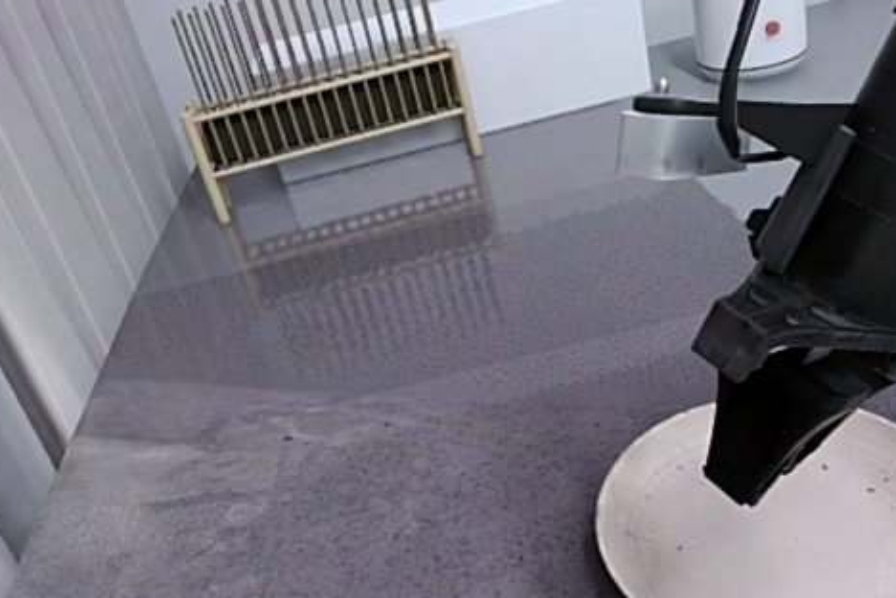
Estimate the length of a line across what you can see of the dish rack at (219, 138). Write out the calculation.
Actual span ≈ 34.2 cm
Edges: (182, 122), (459, 47)
Span in the image = √((459 - 182)² + (122 - 47)²) = 287 px
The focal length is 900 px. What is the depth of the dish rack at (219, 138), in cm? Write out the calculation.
Distance from the camera = focal length × actual span / span in the image = 900 × 34.2 / 287 = 107.2 cm
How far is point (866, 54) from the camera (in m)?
1.196
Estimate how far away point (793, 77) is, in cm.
117.5
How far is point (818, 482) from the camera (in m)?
0.534
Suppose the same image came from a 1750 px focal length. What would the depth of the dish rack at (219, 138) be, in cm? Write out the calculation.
Distance from the camera = focal length × actual span / span in the image = 1750 × 34.2 / 287 = 208.5 cm
